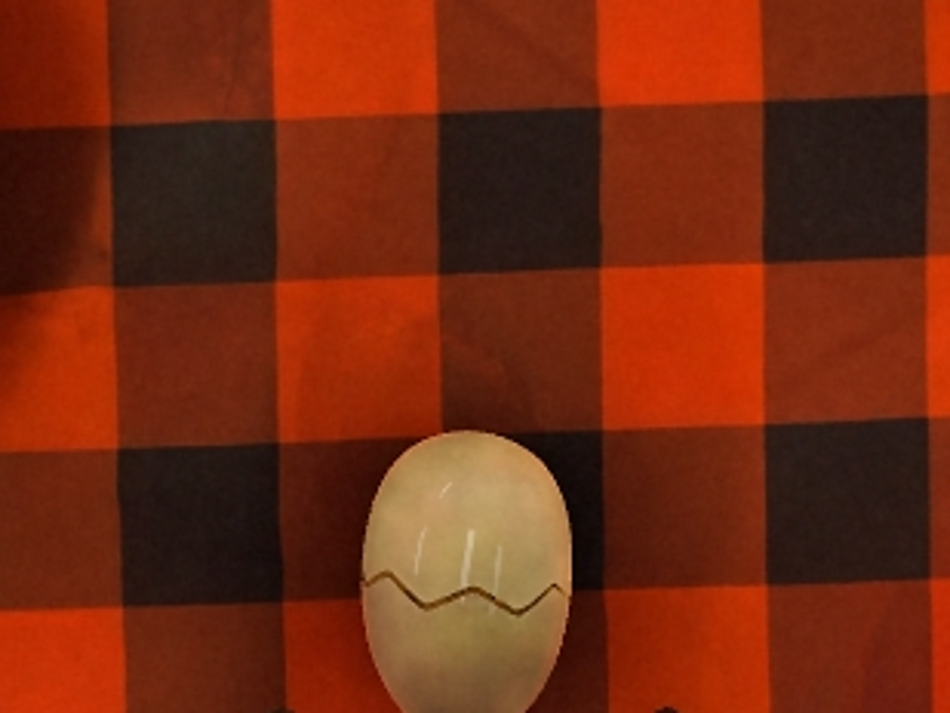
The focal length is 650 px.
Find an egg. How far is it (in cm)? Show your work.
Pixel: (493, 680)
Edges: (372, 653), (553, 667)
Size in the image = √((553 − 372)² + (667 − 653)²) = 182 px
True size ≈ 3.5 cm
Depth = focal length × true size / size in the image = 650 × 3.5 / 182 = 12.5 cm
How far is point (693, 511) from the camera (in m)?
0.162
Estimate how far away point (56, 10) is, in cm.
16.1
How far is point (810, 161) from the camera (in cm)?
16.1
